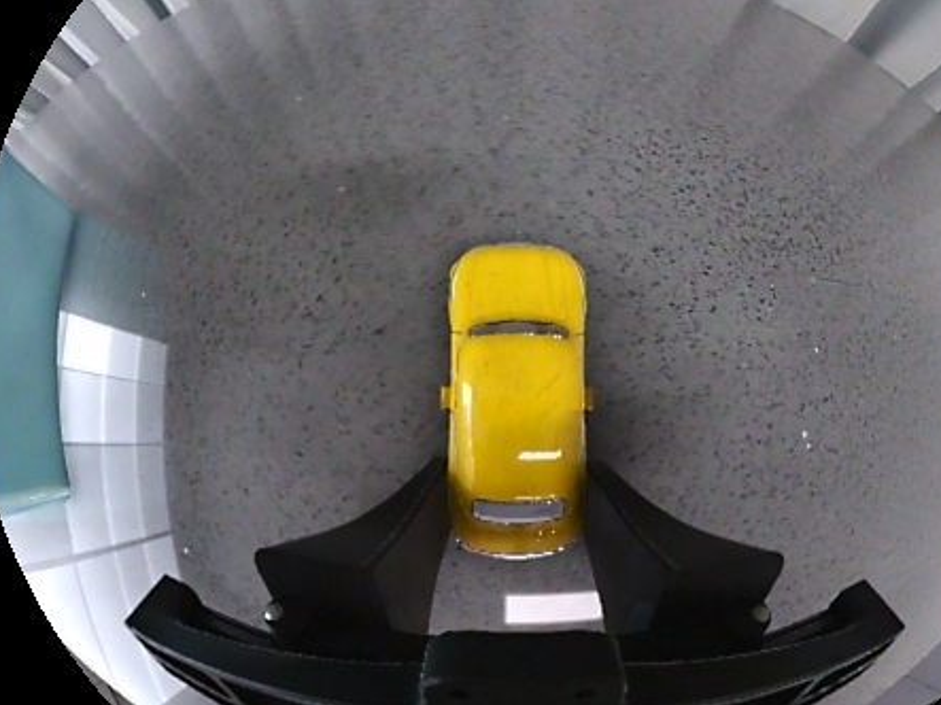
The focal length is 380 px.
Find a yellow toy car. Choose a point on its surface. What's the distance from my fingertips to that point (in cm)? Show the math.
Where the fingertips would meet: at (516, 481), depth ≈ 12.2 cm
Yellow toy car: at (519, 451), depth ≈ 9.3 cm
Ahead = object depth - fingertip depth = 9.3 - 12.2 = -2.9 cm
Right of the fingertips ≈ 0.1 cm
Down from the fingertips ≈ -2.0 cm
Straight-line distance = sqrt(ahead^2 + right^2 + down^2) = sqrt((-2.9)^2 + 0.1^2 + (-2.0)^2) = 3.5 cm
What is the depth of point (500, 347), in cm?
9.8
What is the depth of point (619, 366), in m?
0.14
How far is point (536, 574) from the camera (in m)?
0.12
